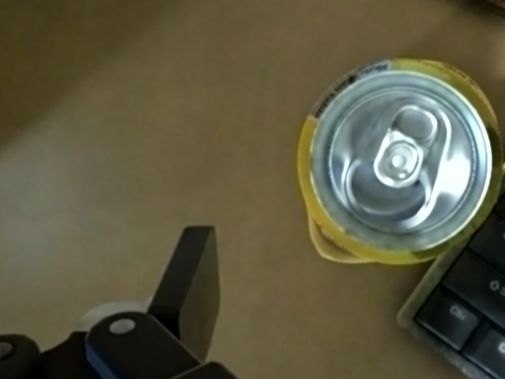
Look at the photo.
(1) Could you tell me the width of the yellow soda can? Use centimetres. Round it.
Solution: 6
(2) How far off is the yellow soda can from whoever took this picture? Use centimetres. Round it.
Solution: 22
